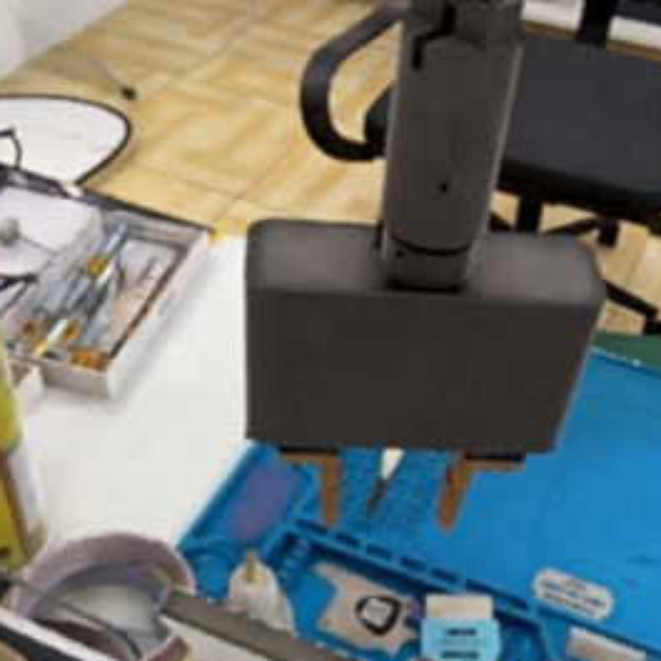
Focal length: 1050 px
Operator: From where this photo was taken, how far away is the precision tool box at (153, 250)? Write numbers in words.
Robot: eighty centimetres
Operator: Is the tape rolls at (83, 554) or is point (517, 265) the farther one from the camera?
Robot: the tape rolls at (83, 554)
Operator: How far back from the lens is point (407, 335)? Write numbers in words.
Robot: forty-one centimetres
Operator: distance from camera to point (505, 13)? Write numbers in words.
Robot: thirty-four centimetres
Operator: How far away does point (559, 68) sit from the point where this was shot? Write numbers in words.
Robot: one hundred seventy-nine centimetres
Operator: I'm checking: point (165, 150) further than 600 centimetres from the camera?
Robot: no
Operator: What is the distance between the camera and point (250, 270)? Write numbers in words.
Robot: forty-one centimetres
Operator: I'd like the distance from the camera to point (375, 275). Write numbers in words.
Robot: forty-one centimetres
